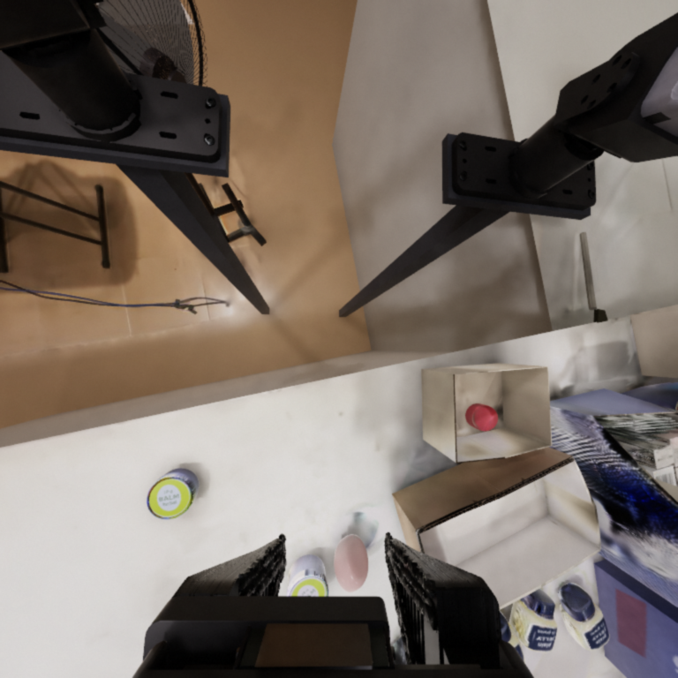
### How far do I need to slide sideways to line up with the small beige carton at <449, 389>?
Just about 4.3 inches right.

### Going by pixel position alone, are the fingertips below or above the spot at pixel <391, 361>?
In the picture, the fingertips are below the spot at pixel <391, 361>.

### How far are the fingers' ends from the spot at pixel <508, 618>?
The fingertips are 13.1 inches from the spot at pixel <508, 618>.

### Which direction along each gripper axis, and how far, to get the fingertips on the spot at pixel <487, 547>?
Using the gripper's own axes, the move from the fingertips to the spot at pixel <487, 547> is 7.1 inches right, 4.0 inches down and 6.4 inches forward.

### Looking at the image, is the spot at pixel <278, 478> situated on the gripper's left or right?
That's left.

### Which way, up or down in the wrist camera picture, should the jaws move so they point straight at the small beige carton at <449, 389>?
Up, in its own frame.

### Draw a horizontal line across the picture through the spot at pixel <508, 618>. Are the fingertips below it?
No.

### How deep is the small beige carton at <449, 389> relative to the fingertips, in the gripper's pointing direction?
Around 3.1 inches to go.

